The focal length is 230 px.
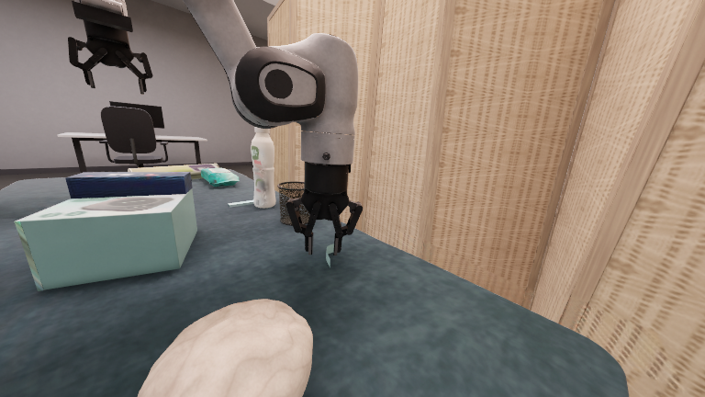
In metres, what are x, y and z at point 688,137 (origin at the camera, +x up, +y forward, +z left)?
(0.108, 0.398, -0.593)

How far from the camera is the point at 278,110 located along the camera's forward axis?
0.932 feet

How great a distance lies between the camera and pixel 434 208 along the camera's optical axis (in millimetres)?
971

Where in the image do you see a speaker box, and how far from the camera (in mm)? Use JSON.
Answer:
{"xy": [148, 242], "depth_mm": 349}

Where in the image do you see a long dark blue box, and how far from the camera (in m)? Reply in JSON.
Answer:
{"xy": [144, 185], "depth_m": 0.412}

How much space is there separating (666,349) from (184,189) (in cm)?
96.1

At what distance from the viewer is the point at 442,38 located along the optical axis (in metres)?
0.828

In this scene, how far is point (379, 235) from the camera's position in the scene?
4.306ft

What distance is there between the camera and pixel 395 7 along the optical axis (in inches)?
41.58

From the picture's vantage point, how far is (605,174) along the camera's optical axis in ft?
1.857

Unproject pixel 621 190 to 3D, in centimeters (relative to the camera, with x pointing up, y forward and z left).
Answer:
(1.6, 47.5, -56.5)

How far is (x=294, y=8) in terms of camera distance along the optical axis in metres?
1.211

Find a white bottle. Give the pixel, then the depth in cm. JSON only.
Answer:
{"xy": [260, 164], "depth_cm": 65.4}

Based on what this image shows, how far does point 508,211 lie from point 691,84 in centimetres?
60.9

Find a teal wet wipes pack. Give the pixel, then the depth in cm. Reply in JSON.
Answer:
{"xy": [221, 177], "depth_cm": 88.9}

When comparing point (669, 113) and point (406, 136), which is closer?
point (669, 113)

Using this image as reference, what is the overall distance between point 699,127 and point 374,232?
1.116 meters

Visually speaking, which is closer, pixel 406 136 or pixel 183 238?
pixel 183 238

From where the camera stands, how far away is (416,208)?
1032mm

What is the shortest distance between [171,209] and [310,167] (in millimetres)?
233

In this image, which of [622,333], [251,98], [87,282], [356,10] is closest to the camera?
[251,98]
